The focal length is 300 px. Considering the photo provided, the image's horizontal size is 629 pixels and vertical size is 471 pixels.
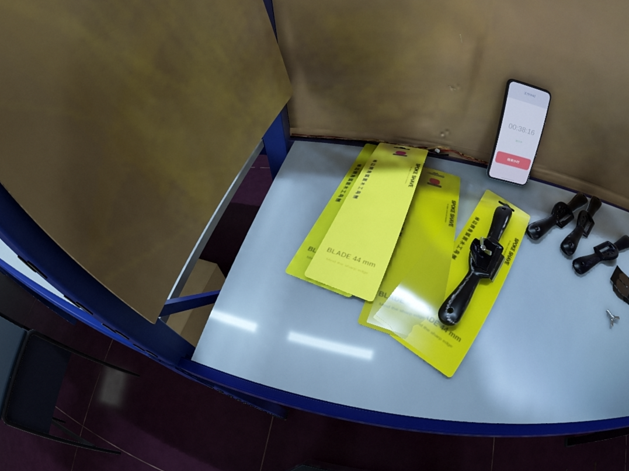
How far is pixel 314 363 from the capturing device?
26.2cm

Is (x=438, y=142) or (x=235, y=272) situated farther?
(x=438, y=142)

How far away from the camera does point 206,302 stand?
1.113ft

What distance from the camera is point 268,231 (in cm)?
36.7

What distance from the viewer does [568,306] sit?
26.7 centimetres

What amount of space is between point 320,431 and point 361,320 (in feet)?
2.578

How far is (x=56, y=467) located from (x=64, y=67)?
1577 millimetres

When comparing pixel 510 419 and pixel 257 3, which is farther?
pixel 257 3

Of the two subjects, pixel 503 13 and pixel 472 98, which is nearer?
pixel 503 13

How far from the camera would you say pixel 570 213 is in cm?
35.1

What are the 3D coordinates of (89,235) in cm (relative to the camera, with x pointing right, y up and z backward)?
(-13.1, 0.2, -13.8)

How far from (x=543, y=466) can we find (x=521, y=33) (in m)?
1.300

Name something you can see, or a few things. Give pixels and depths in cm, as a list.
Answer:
- yellow pack (376, 222): 34.5 cm
- phone (524, 116): 33.3 cm
- black spokeshave (456, 305): 26.8 cm

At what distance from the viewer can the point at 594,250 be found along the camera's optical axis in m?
0.308

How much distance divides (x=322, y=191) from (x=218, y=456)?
95.5cm

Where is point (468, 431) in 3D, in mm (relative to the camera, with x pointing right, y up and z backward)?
(144, -177, -205)

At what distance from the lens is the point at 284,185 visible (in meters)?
0.420

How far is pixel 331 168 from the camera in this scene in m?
0.437
